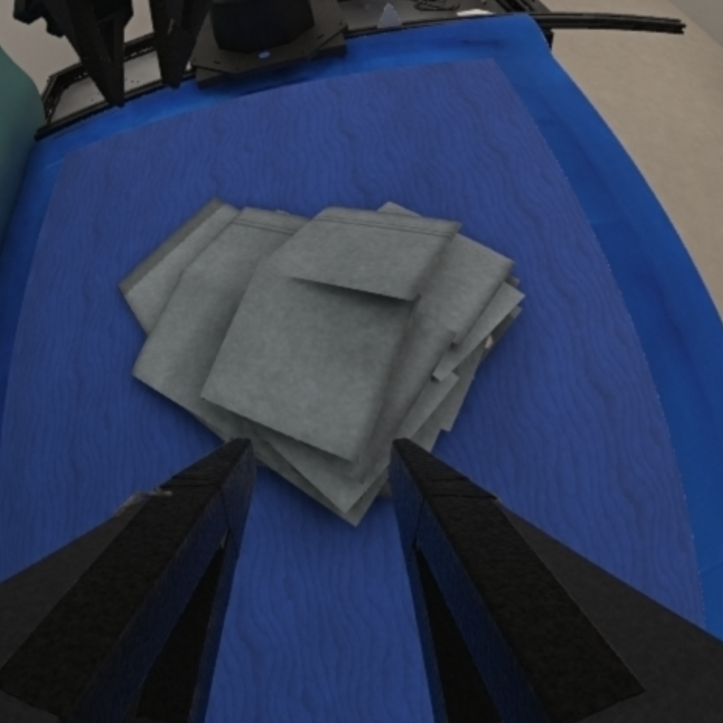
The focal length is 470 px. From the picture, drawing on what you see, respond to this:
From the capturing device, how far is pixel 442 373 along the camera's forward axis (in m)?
0.207

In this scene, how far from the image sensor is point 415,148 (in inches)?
12.76

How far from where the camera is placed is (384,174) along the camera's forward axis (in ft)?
1.038

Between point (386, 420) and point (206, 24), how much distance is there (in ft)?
2.102

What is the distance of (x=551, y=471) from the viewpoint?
0.232 m

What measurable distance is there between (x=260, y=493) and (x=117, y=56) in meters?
0.251

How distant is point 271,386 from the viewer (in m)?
0.211

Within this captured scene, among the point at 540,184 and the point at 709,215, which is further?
the point at 709,215

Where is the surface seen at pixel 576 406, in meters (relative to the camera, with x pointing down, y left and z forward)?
(0.026, -0.119, 0.244)

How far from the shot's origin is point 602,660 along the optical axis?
3.6 centimetres

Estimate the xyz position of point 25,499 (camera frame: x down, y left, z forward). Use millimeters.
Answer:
(96, 220, 248)

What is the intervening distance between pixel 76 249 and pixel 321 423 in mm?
269

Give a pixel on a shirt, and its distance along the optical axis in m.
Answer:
[265,302], 0.224 m

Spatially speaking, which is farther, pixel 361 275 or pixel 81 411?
pixel 81 411

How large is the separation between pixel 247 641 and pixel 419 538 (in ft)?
0.621

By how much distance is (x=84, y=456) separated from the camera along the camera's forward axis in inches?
10.13

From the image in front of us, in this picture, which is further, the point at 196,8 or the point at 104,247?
the point at 104,247

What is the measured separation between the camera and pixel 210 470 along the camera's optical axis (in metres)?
0.080
